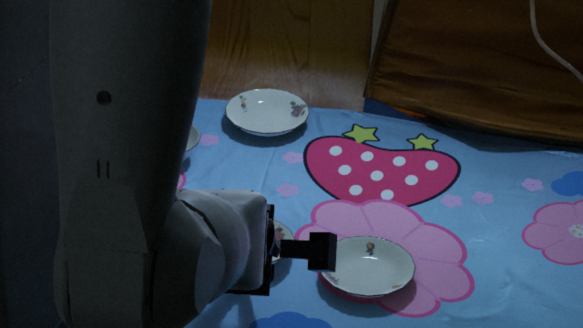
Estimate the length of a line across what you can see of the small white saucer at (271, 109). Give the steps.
True span ≈ 11.5 cm
Edge pixels: (225, 112), (309, 112)
Span in the image = 309 - 225 = 84 px
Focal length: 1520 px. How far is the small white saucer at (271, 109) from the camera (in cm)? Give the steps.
Distance from the camera = focal length · true span / span in the image = 1520 · 11.5 / 84 = 208.1 cm
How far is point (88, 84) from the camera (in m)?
1.033
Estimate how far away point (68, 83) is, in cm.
104.3
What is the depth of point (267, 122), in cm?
208.0
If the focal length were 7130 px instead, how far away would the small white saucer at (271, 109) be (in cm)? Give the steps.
Distance from the camera = focal length · true span / span in the image = 7130 · 11.5 / 84 = 976.1 cm
